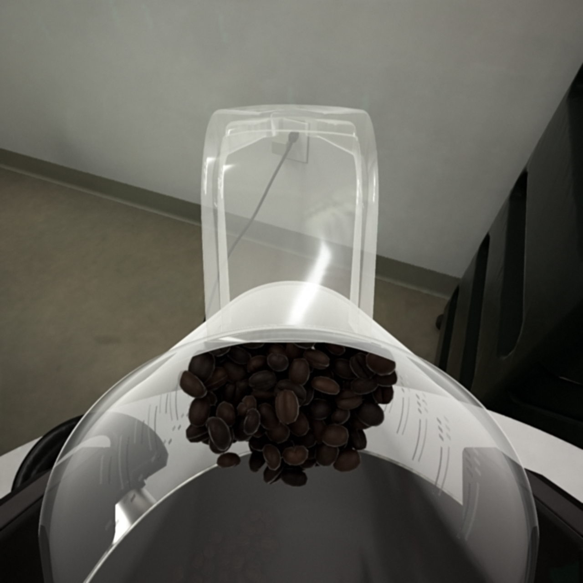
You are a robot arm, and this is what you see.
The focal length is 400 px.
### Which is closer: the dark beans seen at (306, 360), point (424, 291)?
the dark beans seen at (306, 360)

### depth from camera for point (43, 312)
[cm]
~125.8 cm

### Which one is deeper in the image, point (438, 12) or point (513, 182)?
point (513, 182)

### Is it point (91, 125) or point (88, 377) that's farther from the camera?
point (91, 125)

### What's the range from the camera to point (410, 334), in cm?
~123.4 cm

